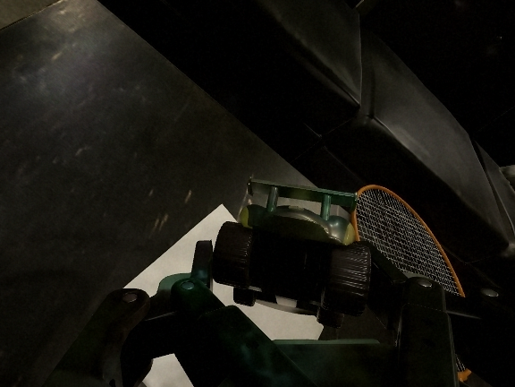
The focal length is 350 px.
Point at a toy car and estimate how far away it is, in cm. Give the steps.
Position in the image: (320, 253)
Endpoints: (215, 241), (371, 263)
Span in pixels = √((371 − 215)² + (263 − 241)²) = 158 px
Real span ≈ 6.1 cm
Depth = focal length × real span ÷ span in pixels = 350 × 6.1 ÷ 158 = 13.5 cm
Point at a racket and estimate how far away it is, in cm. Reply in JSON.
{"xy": [439, 246], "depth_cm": 64.1}
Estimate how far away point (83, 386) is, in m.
0.078
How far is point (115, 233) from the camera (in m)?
0.272
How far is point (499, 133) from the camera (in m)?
1.262
